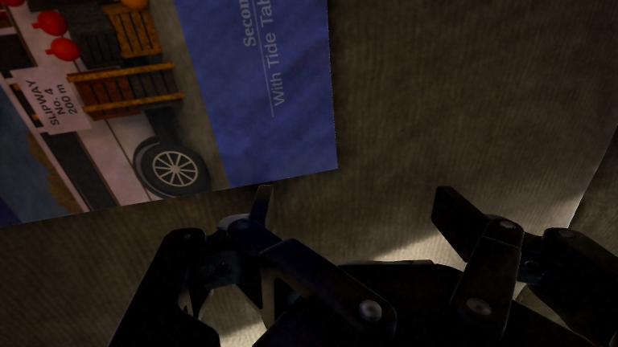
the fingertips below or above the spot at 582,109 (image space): Below.
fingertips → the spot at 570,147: 0.134m.
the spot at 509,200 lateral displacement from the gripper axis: 0.103m right.
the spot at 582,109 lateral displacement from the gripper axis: 0.127m right.
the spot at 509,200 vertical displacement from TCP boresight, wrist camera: 0.012m down.
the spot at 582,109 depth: 0.161m.
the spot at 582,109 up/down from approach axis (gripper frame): 0.045m up.
